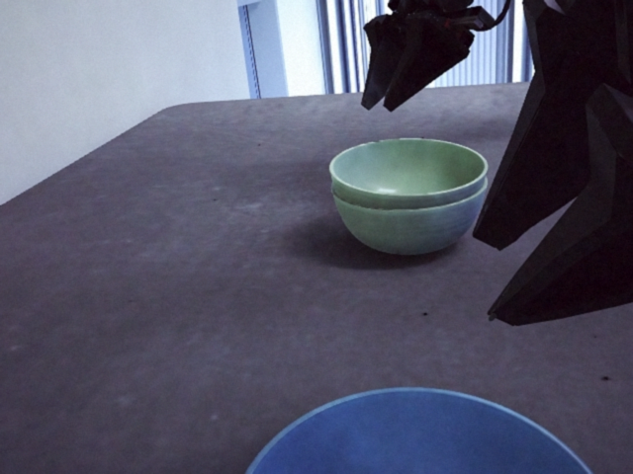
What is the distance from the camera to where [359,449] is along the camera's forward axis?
0.26 m

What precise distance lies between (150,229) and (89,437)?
0.995ft

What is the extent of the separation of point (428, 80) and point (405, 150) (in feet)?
0.23

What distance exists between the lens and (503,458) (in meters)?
0.24

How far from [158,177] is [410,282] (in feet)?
1.44

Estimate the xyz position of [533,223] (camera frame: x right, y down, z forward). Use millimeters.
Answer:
(76, -5, 201)

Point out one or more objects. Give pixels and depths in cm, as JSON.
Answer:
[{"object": "green bowl", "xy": [406, 224], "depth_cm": 44.8}]

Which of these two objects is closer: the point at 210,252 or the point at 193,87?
the point at 210,252

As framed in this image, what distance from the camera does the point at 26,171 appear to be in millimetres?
772

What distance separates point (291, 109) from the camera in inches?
42.34

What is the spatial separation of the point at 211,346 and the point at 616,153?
331 mm

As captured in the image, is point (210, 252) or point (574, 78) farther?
point (210, 252)

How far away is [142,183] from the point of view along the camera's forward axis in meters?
0.75

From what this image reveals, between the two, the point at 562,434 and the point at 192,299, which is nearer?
the point at 562,434

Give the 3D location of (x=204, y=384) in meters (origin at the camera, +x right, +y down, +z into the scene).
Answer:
(-0.070, 0.093, 0.361)

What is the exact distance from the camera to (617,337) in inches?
14.43

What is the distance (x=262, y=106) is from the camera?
3.687 feet

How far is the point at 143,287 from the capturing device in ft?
1.59
